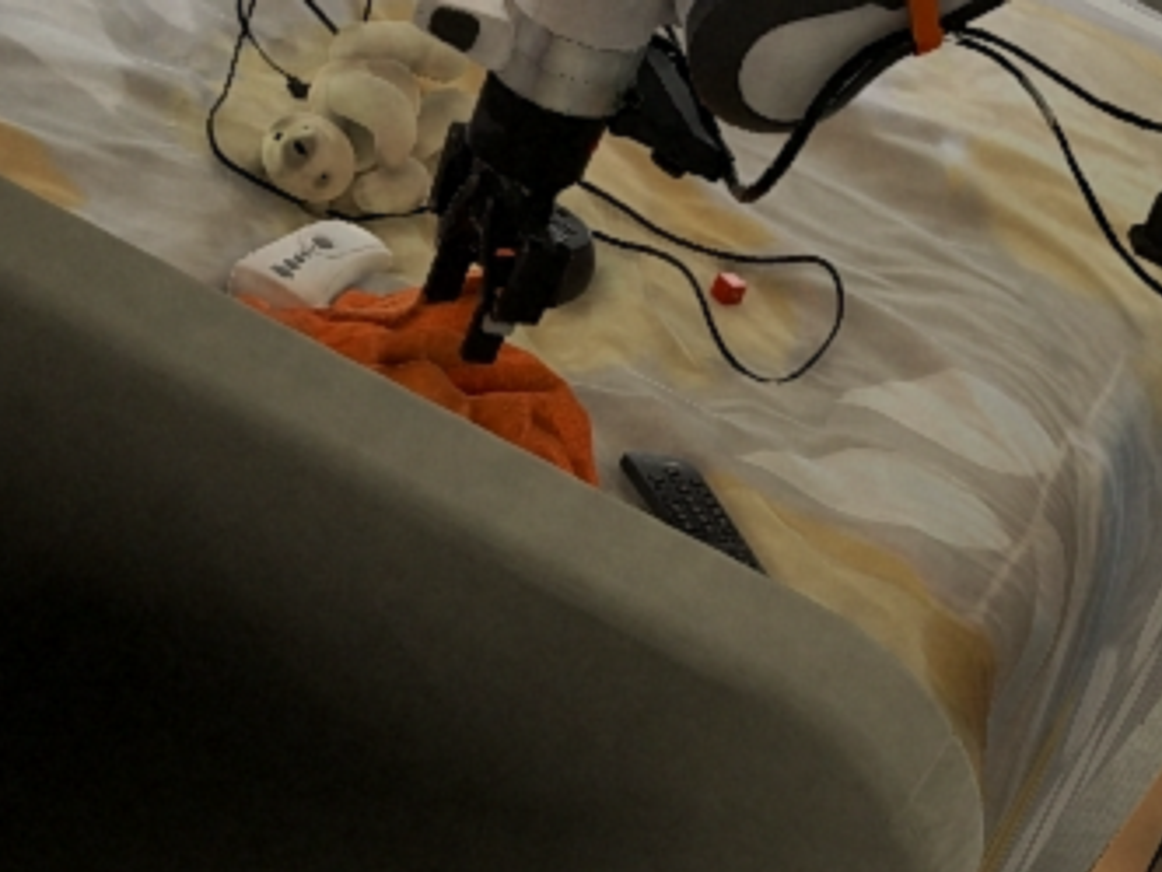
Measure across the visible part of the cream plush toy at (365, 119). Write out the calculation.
Physical span ~ 9.4 cm
Edges: (312, 81), (423, 162)
Apparent span = sqrt((423 - 312)**2 + (162 - 81)**2) = 137 px
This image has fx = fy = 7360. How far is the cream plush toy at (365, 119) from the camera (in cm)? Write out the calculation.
Depth = focal length * physical span / apparent span = 7360 * 9.4 / 137 = 505.0 cm
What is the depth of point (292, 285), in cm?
464.8
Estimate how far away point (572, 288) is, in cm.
480.1
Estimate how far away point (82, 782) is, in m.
3.499
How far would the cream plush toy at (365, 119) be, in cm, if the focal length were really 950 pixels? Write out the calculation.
Depth = focal length * physical span / apparent span = 950 * 9.4 / 137 = 65.2 cm
